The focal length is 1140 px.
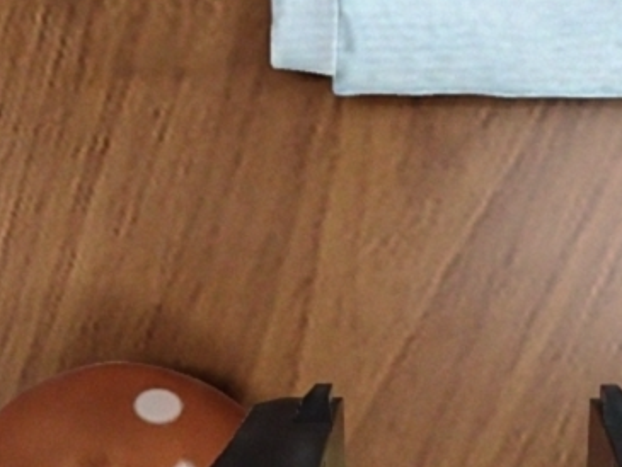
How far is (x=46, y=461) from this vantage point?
0.205 m

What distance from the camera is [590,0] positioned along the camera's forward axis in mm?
198

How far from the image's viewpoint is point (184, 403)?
212 mm

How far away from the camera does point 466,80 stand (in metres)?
0.203

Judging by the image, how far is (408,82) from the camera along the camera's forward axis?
0.204 meters

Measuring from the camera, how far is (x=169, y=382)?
0.216 m

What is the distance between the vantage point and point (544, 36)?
7.88 inches
